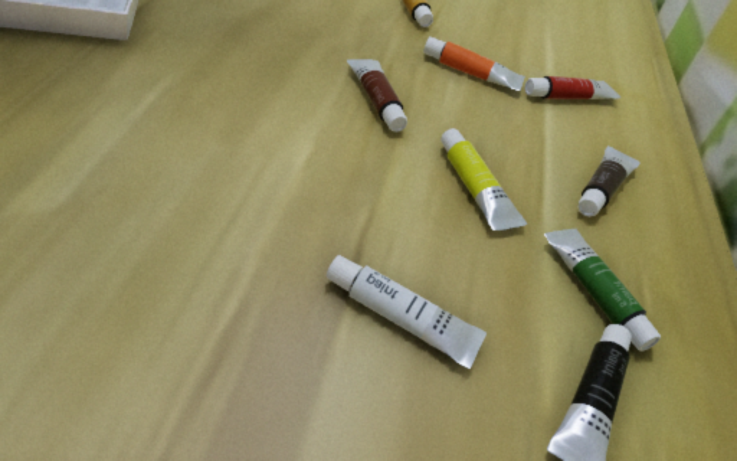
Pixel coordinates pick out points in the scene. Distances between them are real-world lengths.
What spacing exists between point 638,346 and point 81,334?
208mm

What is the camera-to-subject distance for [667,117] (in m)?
0.388

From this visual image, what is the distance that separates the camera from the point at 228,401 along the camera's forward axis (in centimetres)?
19.8

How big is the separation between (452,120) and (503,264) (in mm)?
104

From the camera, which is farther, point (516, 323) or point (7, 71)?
point (7, 71)

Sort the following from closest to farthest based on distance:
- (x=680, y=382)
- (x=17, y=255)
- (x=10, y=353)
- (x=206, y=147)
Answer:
(x=10, y=353) → (x=17, y=255) → (x=680, y=382) → (x=206, y=147)

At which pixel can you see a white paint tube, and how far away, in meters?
[399, 306], 0.225 meters

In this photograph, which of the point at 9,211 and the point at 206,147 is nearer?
the point at 9,211

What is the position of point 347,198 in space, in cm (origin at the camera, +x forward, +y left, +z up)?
(27.6, 1.0, 1.5)

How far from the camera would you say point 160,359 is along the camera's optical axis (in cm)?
20.3

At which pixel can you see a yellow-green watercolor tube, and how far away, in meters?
(464,153), 0.297 meters

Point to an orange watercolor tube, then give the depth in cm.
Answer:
(451,55), 36.8 cm

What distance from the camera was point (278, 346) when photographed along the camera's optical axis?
21.6cm

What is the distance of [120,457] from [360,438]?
73 millimetres

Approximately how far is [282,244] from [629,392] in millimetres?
148

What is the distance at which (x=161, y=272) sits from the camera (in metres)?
0.227

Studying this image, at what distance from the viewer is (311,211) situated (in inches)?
10.46

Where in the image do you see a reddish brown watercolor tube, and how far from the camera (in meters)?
[377, 88], 0.323 meters

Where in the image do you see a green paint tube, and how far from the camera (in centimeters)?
[596, 280], 25.7 centimeters

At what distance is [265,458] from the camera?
0.187 metres

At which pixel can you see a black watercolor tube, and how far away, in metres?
(579, 444), 0.204 metres

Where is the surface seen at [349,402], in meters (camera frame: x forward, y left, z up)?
(0.206, 0.007, -0.058)

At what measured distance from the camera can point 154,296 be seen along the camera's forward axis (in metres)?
0.220
